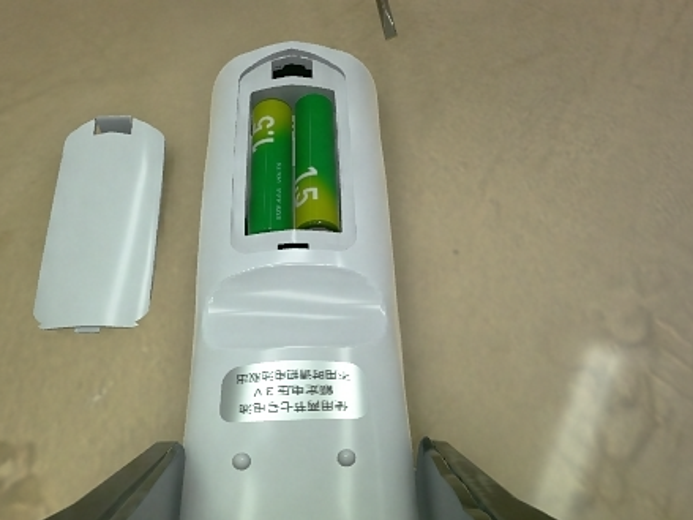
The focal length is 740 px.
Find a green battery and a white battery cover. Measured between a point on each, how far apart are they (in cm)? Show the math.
Green battery: pixel (308, 133), depth ≈ 17.9 cm
White battery cover: pixel (104, 231), depth ≈ 18.2 cm
Offset in the image plane ≈ 5.5 cm
Depth offset = 18.2 − 17.9 = 0.3 cm
Total distance = √(offset in the image plane² + depth offset²) = √(5.5² + 0.3²) = 5.5 cm
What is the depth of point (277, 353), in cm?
14.2
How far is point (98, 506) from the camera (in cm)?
10.2
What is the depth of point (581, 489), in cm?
15.0
